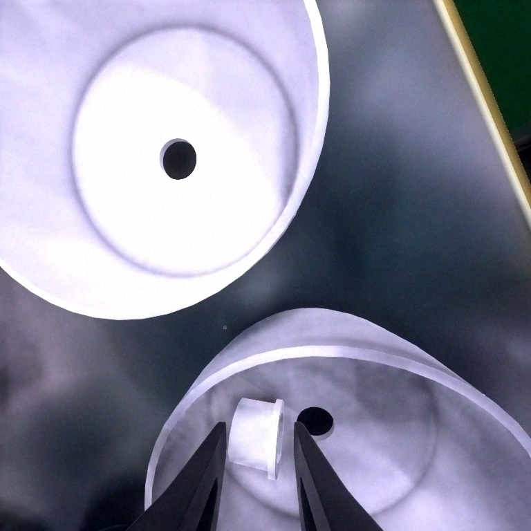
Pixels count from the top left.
Is the target, the spot at (215,413), left or right of where the fingers are?
=> left
Move the end effector until it points at the spot at (232,137) — how far in each direction, sideways and vertical?
=> left: 1.1 centimetres, then up: 11.8 centimetres
How much reach is still needed along the approach axis to get level with the spot at (359,289)?
=> approximately 2.6 centimetres
The spot at (359,289), left or right of the fingertips, and how much?
=> right: 4.8 centimetres
